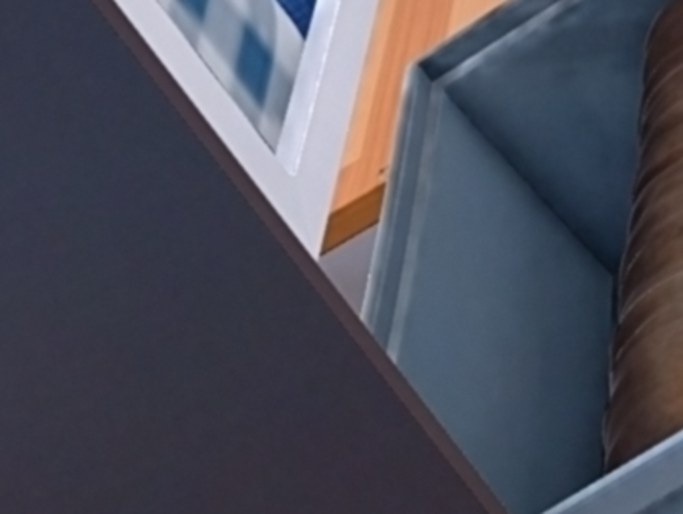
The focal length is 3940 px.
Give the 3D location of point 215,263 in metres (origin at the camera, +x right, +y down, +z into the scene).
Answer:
(-0.020, 0.001, 0.622)

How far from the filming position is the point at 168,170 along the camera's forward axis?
61.5 centimetres

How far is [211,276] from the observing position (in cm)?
62.3

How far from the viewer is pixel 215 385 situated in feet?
2.073

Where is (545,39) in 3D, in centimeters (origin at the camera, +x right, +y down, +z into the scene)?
(4.5, -4.8, 87.5)

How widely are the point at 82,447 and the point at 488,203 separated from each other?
0.238 m

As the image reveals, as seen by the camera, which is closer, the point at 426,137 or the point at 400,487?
the point at 400,487

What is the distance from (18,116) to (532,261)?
265 millimetres

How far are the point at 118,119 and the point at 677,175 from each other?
0.607 feet

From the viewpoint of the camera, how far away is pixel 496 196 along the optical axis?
0.868 m

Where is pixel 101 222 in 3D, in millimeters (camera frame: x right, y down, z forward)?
(-38, -5, 620)

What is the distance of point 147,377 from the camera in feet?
2.075

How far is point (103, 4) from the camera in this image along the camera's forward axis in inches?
23.88

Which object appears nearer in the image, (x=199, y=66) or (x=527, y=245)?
(x=199, y=66)

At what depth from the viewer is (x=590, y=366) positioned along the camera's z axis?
85.0 cm

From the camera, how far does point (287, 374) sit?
630 mm

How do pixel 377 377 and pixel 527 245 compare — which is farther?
pixel 527 245

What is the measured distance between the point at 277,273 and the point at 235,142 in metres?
0.022

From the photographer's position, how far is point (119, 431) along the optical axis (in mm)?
638

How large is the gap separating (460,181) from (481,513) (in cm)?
22.6

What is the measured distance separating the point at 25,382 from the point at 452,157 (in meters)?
0.242
